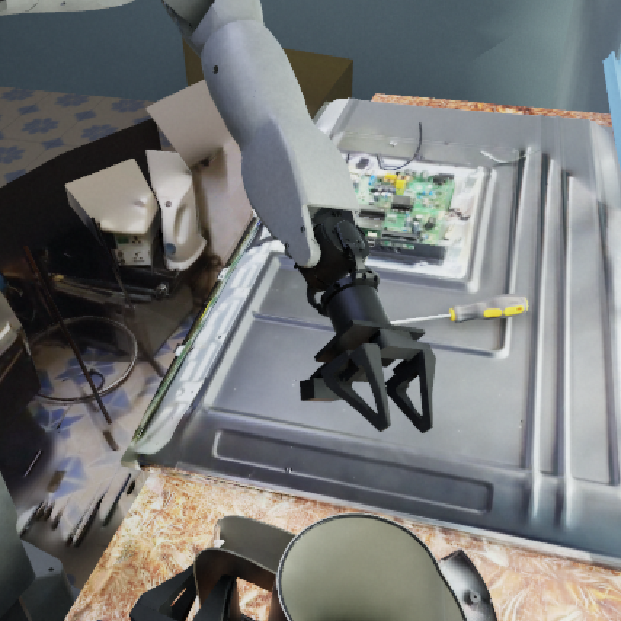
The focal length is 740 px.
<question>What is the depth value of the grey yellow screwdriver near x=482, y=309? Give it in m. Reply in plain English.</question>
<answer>The grey yellow screwdriver near x=482, y=309 is at a depth of 1.01 m.</answer>
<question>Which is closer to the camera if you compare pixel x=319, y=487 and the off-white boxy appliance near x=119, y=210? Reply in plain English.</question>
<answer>Looking at pixel x=319, y=487 and the off-white boxy appliance near x=119, y=210, the camera sits closer to pixel x=319, y=487.</answer>
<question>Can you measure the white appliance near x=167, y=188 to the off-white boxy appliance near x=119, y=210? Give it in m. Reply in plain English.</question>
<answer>The real-world distance between the white appliance near x=167, y=188 and the off-white boxy appliance near x=119, y=210 is approximately 0.22 m.</answer>
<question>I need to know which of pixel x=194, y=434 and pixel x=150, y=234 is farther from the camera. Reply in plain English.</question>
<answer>Checking pixel x=194, y=434 against pixel x=150, y=234, the farther from the camera turns out to be pixel x=150, y=234.</answer>
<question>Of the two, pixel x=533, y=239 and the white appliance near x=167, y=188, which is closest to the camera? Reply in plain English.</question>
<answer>In this photo, of pixel x=533, y=239 and the white appliance near x=167, y=188, the one closer to the camera is pixel x=533, y=239.</answer>
